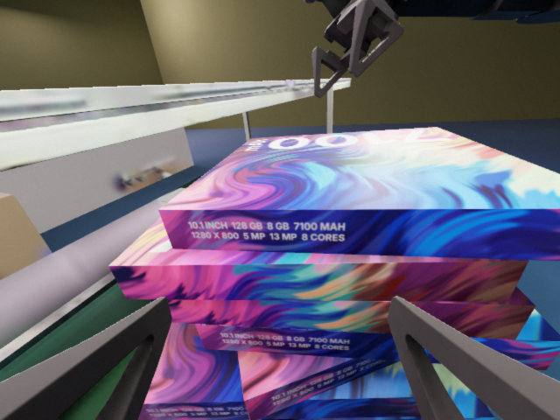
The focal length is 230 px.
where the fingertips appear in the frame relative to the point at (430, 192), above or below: Below
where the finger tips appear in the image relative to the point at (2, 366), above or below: Above
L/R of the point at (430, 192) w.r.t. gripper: Right
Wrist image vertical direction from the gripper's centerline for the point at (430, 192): Up
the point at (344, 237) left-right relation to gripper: Right
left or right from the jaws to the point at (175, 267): Left
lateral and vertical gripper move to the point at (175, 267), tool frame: 3.0 in left, then 0.9 in down
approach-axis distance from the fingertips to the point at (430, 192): 2.7 in
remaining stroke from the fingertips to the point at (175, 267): 2.4 in
